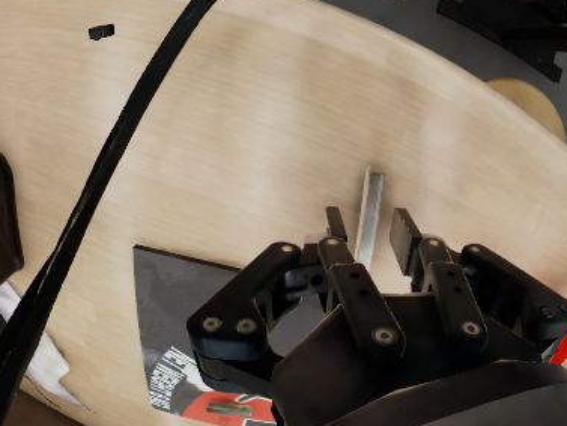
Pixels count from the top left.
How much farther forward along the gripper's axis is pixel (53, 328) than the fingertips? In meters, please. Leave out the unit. 0.011
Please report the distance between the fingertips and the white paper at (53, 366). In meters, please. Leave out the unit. 0.392
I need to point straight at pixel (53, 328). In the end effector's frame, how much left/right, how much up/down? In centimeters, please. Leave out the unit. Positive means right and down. (-29.7, 12.7)
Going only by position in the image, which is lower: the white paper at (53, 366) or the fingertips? the white paper at (53, 366)
